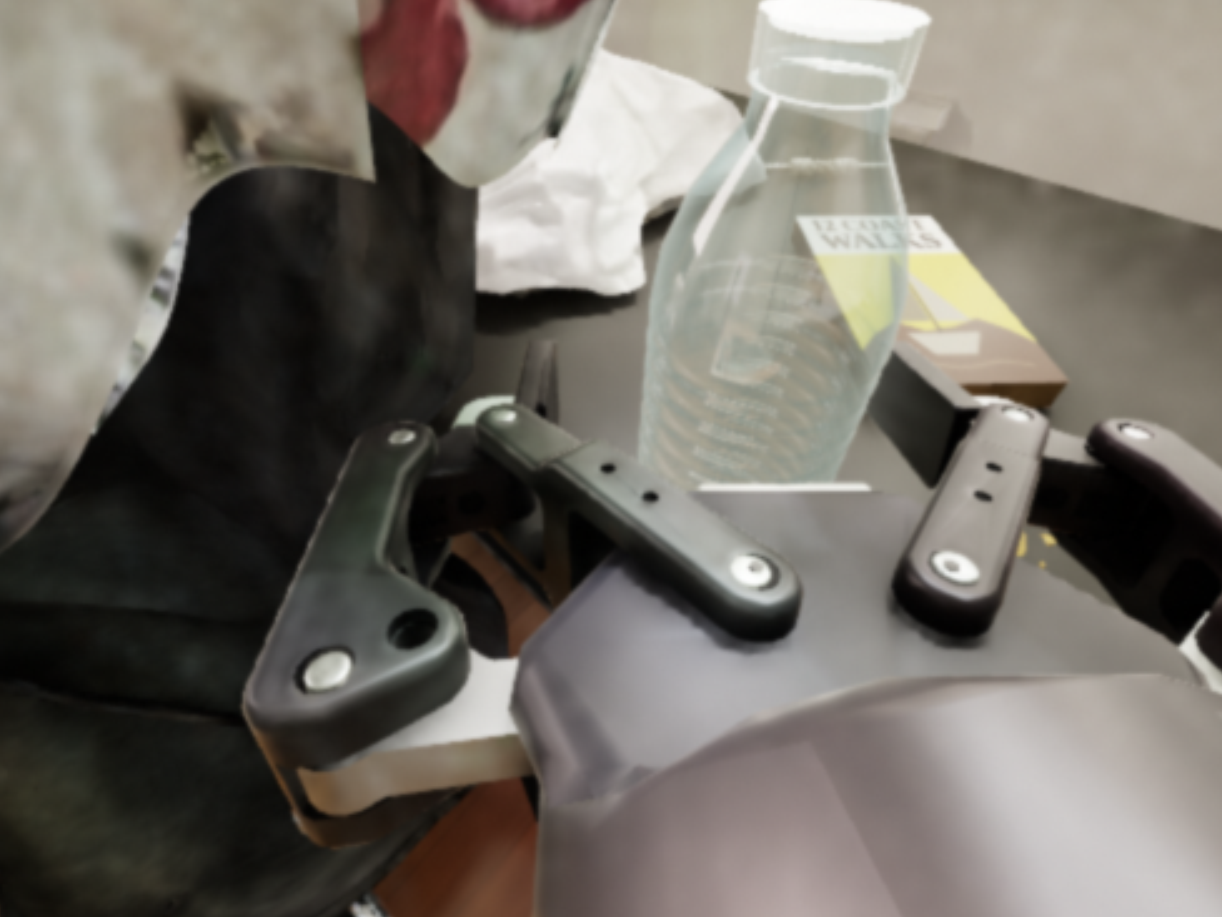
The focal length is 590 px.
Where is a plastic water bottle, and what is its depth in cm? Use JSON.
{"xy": [742, 316], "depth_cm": 12.1}
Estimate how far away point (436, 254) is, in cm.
25.5
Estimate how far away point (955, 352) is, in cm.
32.2
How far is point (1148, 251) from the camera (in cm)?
44.5
